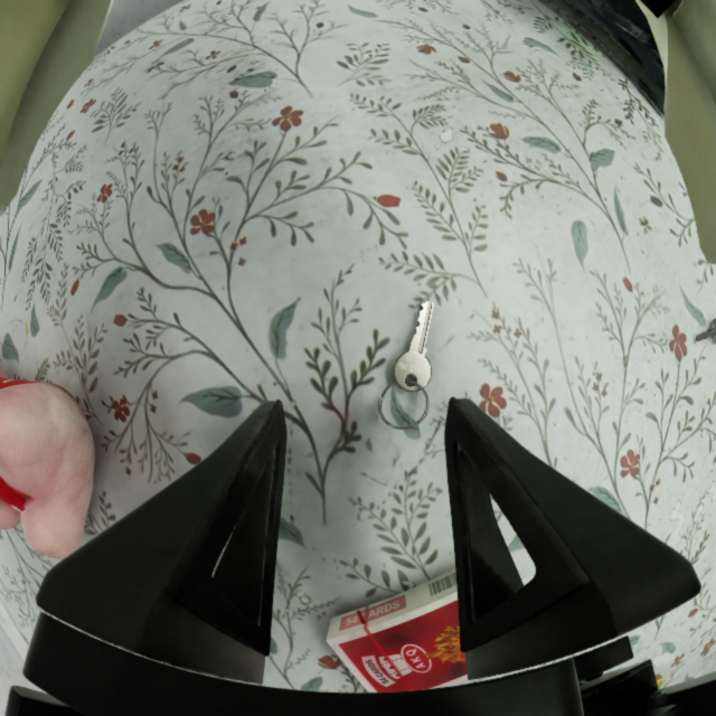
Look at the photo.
Q: Determine if the end effector, advanced 0.02 m along its pointing direction, would still be short of the silver key at [416, 367].
A: yep
Q: Is my hand nearer to pixel [206, 16] or to pixel [206, 309]?
A: pixel [206, 309]
Q: Does the silver key at [416, 367] sit on the left-hand side of the gripper in this picture?
A: nope
Q: How far in front of the end effector tip, along its axis, is pixel [578, 322] in meters? Digits only.
A: 0.055
